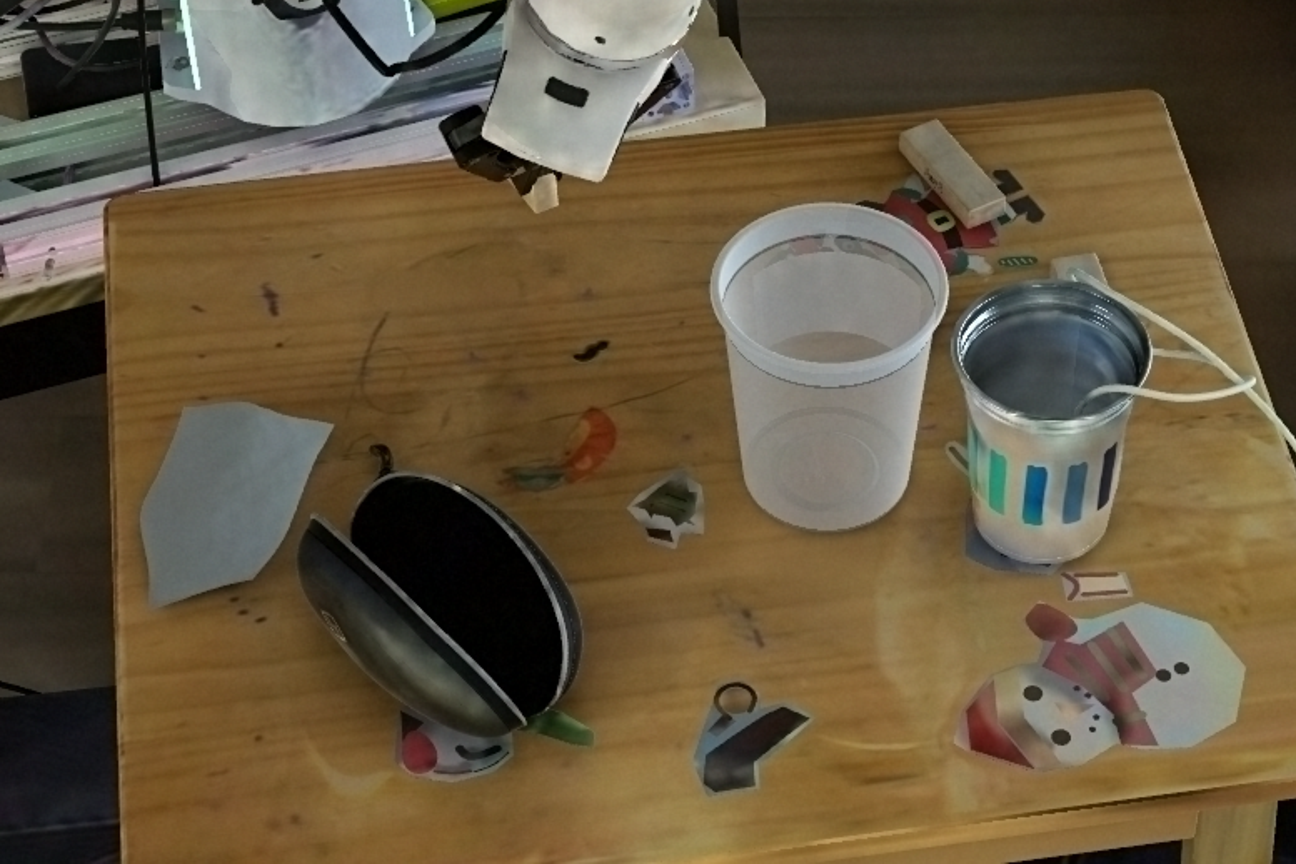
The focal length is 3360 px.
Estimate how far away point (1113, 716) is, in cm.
163.9
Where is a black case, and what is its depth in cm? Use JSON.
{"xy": [461, 614], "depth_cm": 167.1}
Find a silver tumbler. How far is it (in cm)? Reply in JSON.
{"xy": [1006, 371], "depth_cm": 170.1}
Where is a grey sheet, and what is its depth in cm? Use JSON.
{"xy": [221, 512], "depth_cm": 169.7}
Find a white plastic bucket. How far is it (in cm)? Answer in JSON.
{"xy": [849, 402], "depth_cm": 163.6}
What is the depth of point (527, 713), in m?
1.617
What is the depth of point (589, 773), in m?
1.610
